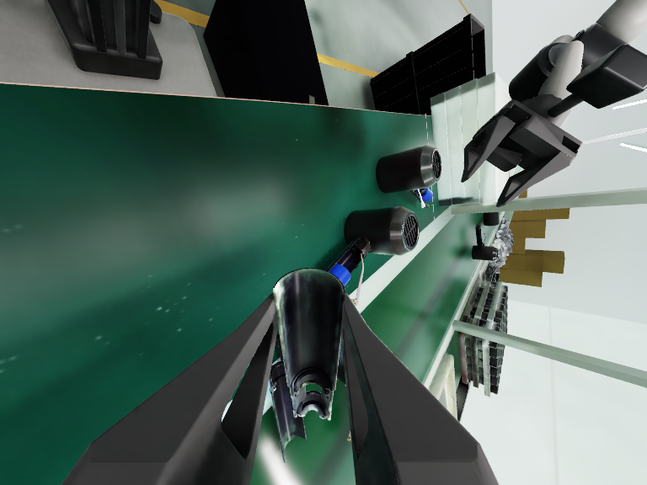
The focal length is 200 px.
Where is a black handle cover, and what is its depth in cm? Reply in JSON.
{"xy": [314, 313], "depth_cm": 12.9}
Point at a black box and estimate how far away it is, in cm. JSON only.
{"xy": [235, 64], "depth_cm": 74.0}
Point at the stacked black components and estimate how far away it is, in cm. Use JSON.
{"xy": [496, 357], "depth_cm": 82.1}
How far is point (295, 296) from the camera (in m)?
0.117
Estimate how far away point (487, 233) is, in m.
1.375
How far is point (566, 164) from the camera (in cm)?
24.1
